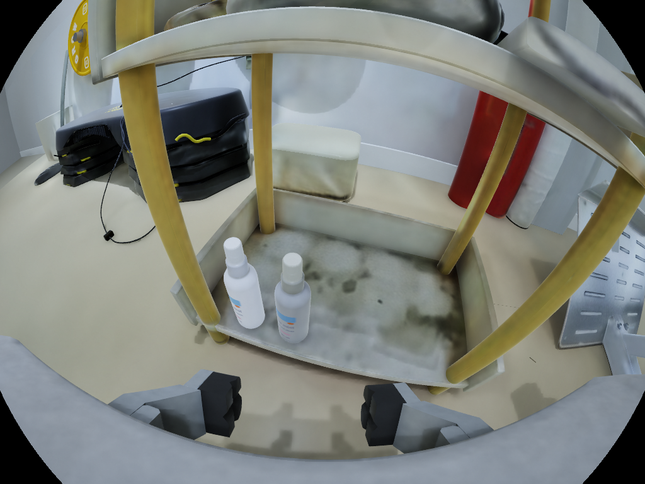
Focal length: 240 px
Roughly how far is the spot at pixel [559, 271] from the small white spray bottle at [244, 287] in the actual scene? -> 28 centimetres
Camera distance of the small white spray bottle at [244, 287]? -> 23 centimetres
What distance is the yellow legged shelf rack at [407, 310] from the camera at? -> 33 centimetres
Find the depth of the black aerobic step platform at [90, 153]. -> 63 centimetres
